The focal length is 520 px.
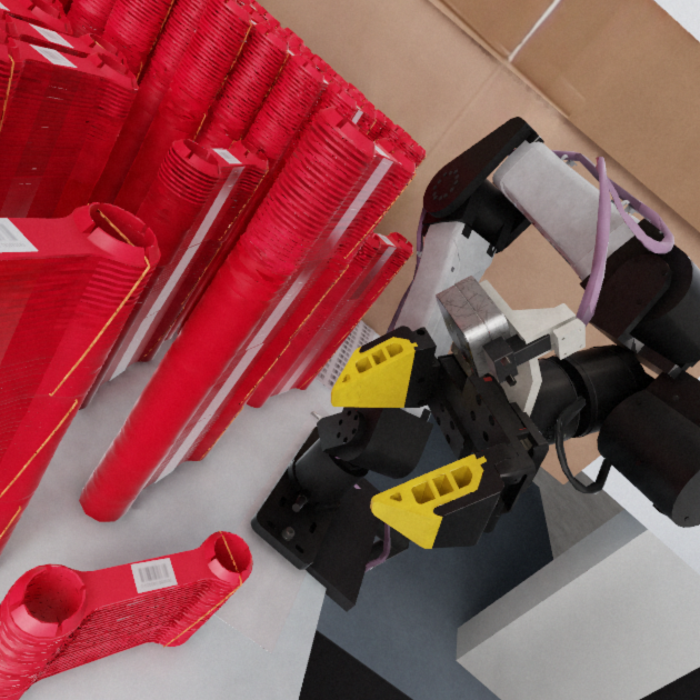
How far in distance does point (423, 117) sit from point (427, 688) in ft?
4.896

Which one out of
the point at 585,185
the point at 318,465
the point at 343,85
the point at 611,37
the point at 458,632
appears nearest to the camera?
the point at 585,185

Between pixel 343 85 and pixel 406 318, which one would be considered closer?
pixel 406 318

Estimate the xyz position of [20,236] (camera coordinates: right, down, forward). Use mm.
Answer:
(-114, -39, 179)

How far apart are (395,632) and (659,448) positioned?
59.10 inches

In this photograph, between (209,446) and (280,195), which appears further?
(209,446)

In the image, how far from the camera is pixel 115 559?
388mm

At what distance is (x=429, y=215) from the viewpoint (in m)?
0.551

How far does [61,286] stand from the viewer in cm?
20.0

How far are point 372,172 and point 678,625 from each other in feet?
5.448

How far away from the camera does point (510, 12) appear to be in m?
0.818

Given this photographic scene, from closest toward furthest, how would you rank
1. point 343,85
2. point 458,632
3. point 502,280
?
1. point 343,85
2. point 502,280
3. point 458,632

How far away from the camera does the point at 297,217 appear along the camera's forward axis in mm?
280

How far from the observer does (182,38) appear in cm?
45.1

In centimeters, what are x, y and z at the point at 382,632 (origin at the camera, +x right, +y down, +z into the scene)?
(9.6, 82.4, 153.3)

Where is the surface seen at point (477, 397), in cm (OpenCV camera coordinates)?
(7.7, 2.9, 31.5)

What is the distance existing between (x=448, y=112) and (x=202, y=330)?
2.571ft

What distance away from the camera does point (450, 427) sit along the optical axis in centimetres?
35.7

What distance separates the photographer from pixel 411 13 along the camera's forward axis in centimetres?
87.5

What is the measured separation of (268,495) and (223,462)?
0.056 m

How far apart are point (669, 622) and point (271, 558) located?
1.458 meters

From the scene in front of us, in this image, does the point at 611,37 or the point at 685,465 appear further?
the point at 611,37

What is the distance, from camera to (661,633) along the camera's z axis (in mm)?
1454
